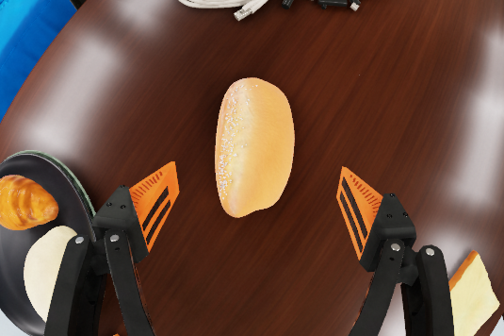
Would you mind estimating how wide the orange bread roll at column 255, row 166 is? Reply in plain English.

Best guess: 7.4 cm.

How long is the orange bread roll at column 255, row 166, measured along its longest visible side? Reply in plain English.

I'd say 12.9 cm.

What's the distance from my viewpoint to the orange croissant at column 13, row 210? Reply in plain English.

Estimated at 24.5 cm.

